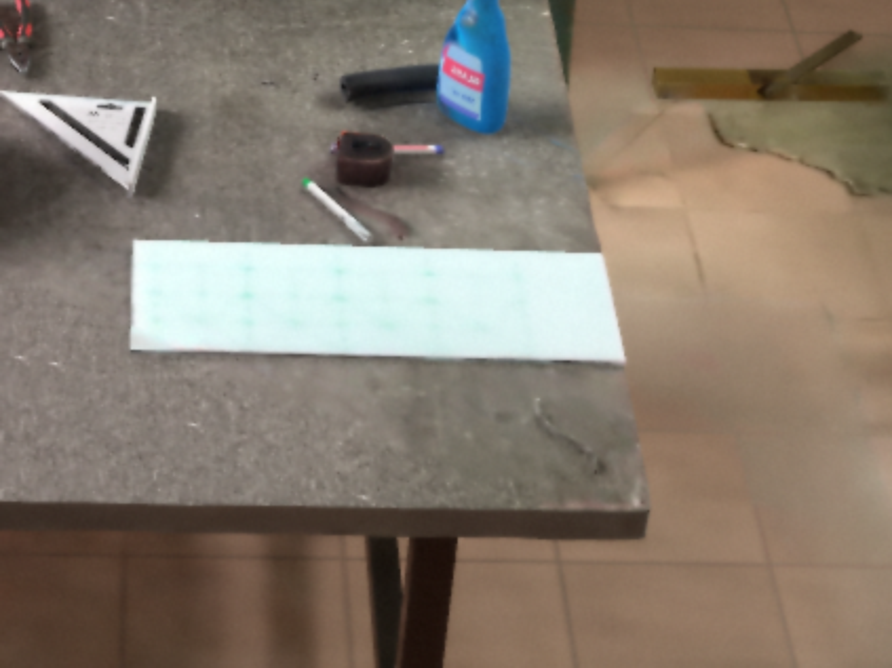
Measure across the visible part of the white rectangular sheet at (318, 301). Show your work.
Real size ≈ 51.7 cm
Opposite edges: (130, 296), (615, 310)
Apparent size = sqrt((615 - 130)^2 + (310 - 296)^2) = 485 px
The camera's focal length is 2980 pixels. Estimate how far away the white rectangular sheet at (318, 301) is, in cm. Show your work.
Distance = focal length * real size / apparent size = 2980 * 51.7 / 485 = 317.7 cm
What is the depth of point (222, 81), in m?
3.538
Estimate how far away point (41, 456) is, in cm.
291.3
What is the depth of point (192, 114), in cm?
346.8
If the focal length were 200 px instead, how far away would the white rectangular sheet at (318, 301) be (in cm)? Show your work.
Distance = focal length * real size / apparent size = 200 * 51.7 / 485 = 21.3 cm
